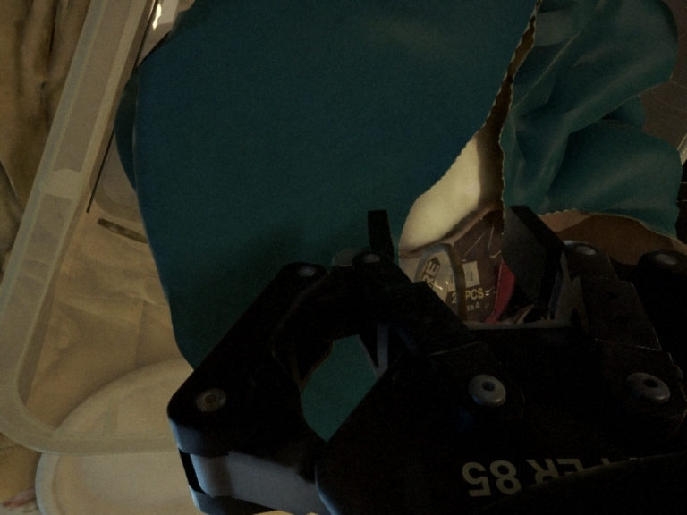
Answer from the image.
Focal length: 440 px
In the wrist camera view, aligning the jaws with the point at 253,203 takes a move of 8 cm to the left and 0 cm up.
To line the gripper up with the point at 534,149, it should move 7 cm to the right and 1 cm up.
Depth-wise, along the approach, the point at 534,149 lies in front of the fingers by 9 cm.
